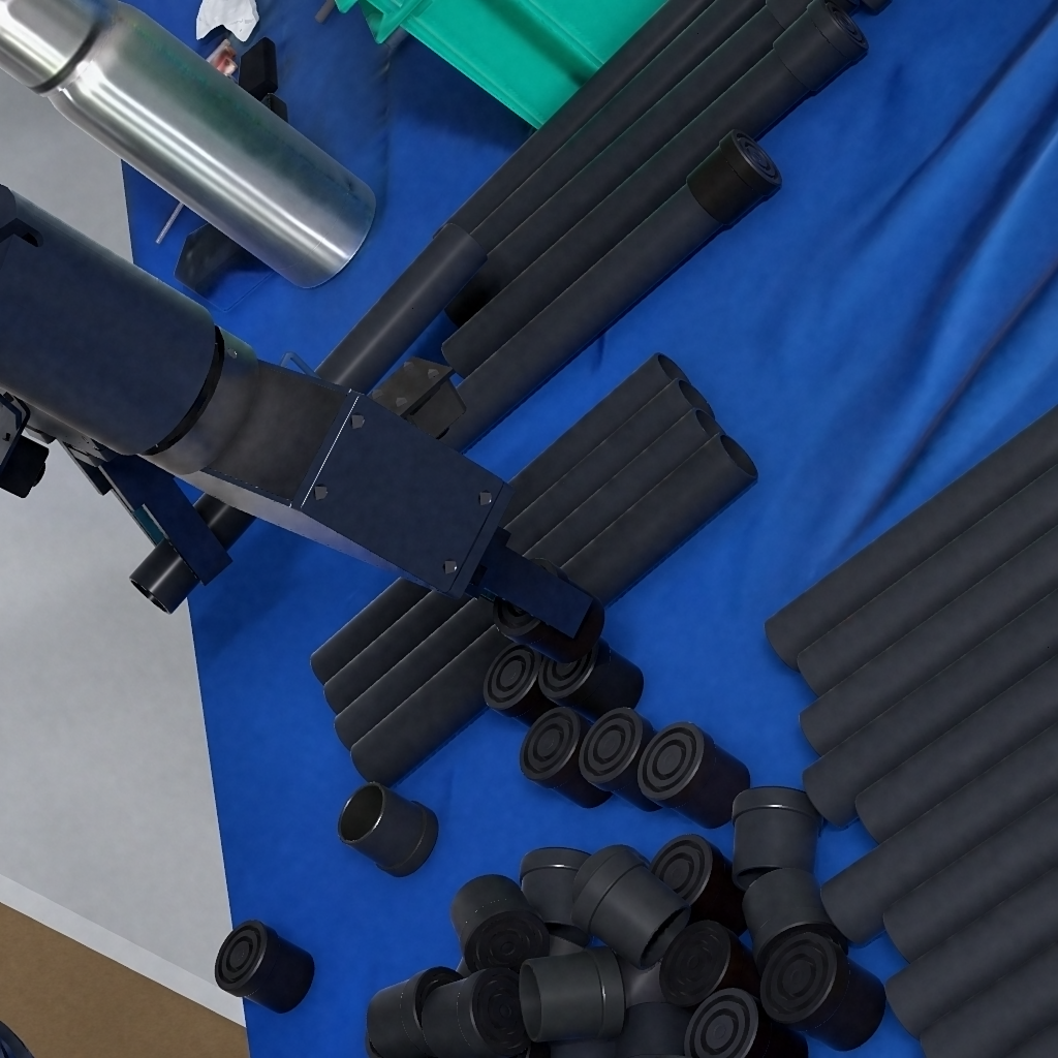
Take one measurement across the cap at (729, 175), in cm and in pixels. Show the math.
Real size: about 3.0 cm
Opposite edges: (709, 155), (756, 202)
Size in the image = sqrt((756 - 709)^2 + (202 - 155)^2) = 66 px
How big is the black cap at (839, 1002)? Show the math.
Real size: about 4.3 cm
Opposite edges: (768, 960), (879, 1026)
Size in the image = sqrt((879 - 768)^2 + (1026 - 960)^2) = 129 px
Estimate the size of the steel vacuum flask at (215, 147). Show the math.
Real size: about 17.9 cm
Opposite edges: (94, 57), (356, 251)
Size in the image = sqrt((356 - 94)^2 + (251 - 57)^2) = 326 px
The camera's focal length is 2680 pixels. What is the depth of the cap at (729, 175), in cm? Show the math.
Distance from the camera = focal length * real size / size in the image = 2680 * 3.0 / 66 = 121.8 cm
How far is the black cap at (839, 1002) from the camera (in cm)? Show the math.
Distance from the camera = focal length * real size / size in the image = 2680 * 4.3 / 129 = 89.3 cm
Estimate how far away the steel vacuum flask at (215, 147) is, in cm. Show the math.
Distance from the camera = focal length * real size / size in the image = 2680 * 17.9 / 326 = 147.2 cm
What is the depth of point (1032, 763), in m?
0.88
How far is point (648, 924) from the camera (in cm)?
93.3
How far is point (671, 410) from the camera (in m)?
1.13
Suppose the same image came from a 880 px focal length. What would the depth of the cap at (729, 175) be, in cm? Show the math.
Distance from the camera = focal length * real size / size in the image = 880 * 3.0 / 66 = 40.0 cm
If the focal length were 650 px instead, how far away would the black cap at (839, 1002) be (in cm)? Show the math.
Distance from the camera = focal length * real size / size in the image = 650 * 4.3 / 129 = 21.7 cm
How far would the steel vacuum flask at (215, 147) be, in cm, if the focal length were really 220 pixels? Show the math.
Distance from the camera = focal length * real size / size in the image = 220 * 17.9 / 326 = 12.1 cm
